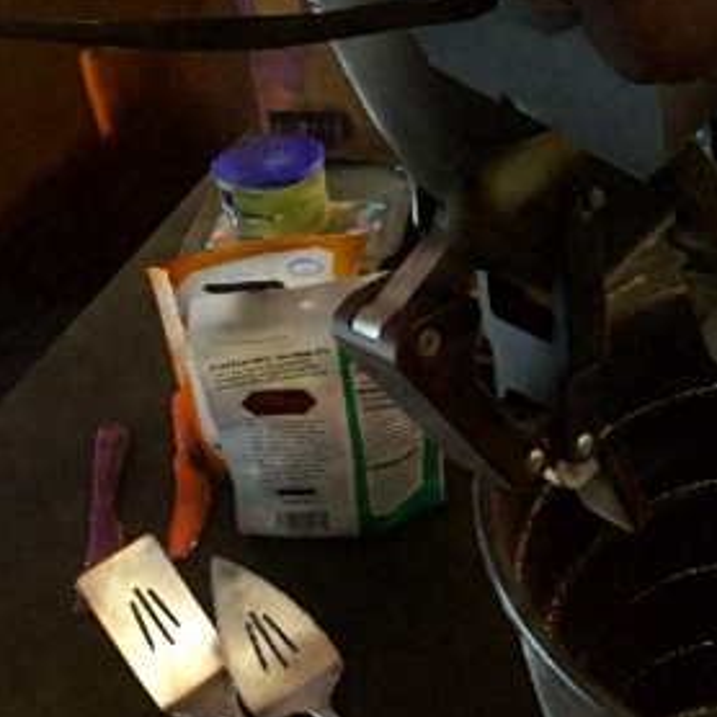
[INFO] deeper object, the silver slotted turner at pixel (192,687) vs the orange plastic knife at pixel (184,462): the orange plastic knife
[INFO] farther of the pointed cake server at pixel (241,589) and the green can at pixel (251,156): the green can
[INFO] the point at (279,228) distance to camera: 93.1 cm
[INFO] farther-by the point at (135,135) vs the point at (202,478): 127.1 cm
